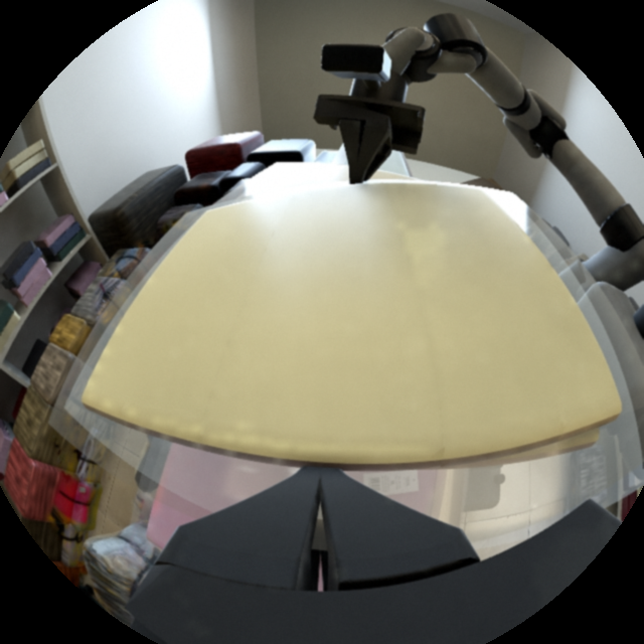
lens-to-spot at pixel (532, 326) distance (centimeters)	8.1
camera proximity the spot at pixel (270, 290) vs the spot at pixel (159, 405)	spot at pixel (159, 405)
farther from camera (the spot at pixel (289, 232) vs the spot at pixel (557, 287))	spot at pixel (289, 232)
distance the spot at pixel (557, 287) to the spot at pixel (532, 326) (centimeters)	4.6
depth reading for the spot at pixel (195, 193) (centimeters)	125.7
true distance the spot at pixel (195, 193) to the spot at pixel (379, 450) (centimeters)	165.5
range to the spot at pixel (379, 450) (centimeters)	6.4
